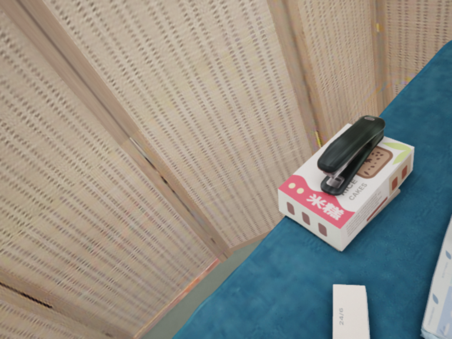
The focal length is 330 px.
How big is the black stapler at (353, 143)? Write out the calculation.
Physical span ≈ 12.9 cm
Edges: (321, 188), (374, 115)
Span in pixels = √((374 - 321)² + (188 - 115)²) = 90 px
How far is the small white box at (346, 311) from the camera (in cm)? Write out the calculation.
Physical span ≈ 3.8 cm
Edges: (333, 311), (367, 311)
Span in pixels = 367 - 333 = 34 px
Depth = focal length × physical span / span in pixels = 330 × 3.8 / 34 = 36.9 cm
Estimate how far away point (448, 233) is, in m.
0.390
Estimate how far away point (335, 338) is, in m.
0.365
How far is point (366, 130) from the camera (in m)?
0.444
